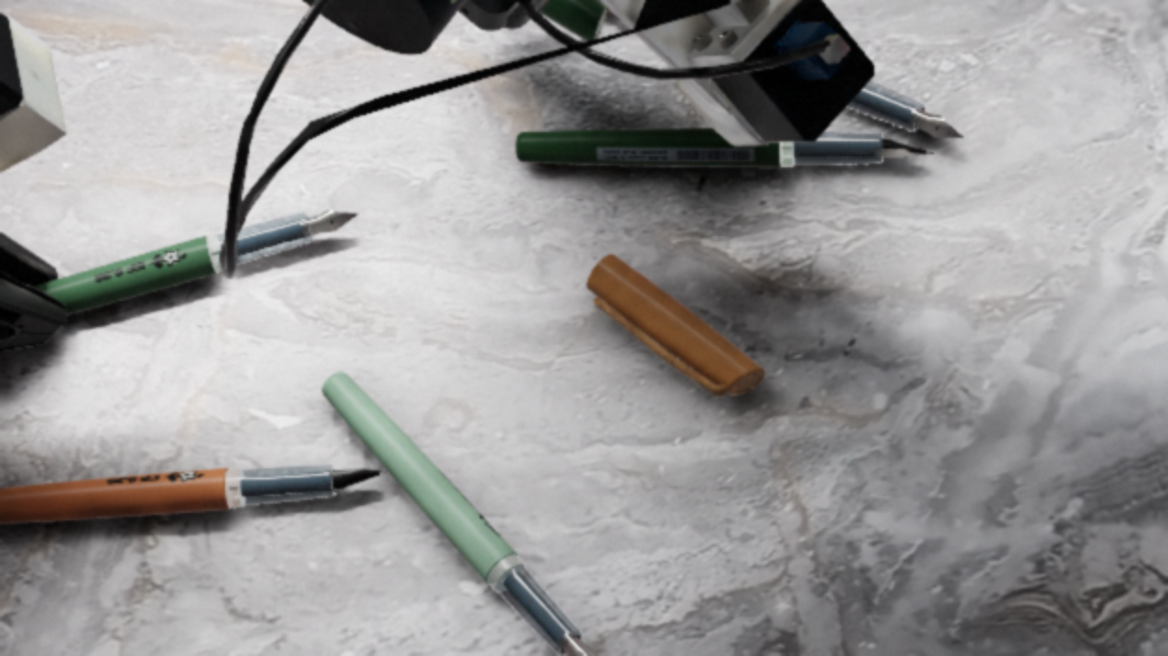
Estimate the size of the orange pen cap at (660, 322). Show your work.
Real size ~ 5.9 cm
Edges: (591, 269), (749, 391)
Size in pixels = sqrt((749 - 591)**2 + (391 - 269)**2) = 200 px
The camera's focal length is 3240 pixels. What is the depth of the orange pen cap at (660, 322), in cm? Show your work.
Distance = focal length * real size / size in pixels = 3240 * 5.9 / 200 = 95.6 cm
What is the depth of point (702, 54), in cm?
87.0
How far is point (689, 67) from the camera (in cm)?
84.0
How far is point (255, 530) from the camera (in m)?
0.919
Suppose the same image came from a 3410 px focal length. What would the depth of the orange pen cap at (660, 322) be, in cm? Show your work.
Distance = focal length * real size / size in pixels = 3410 * 5.9 / 200 = 100.6 cm
